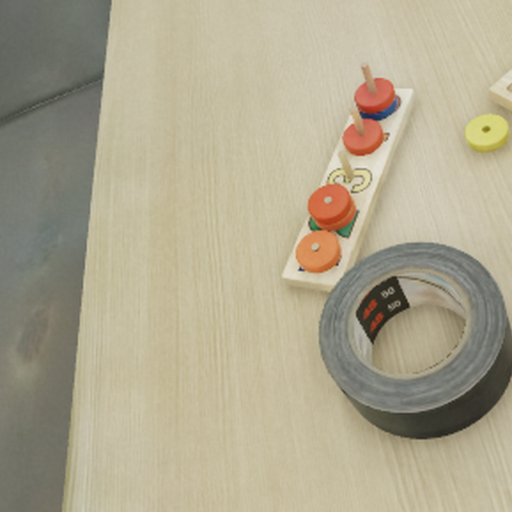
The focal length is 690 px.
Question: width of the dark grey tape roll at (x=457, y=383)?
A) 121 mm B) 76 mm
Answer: A) 121 mm

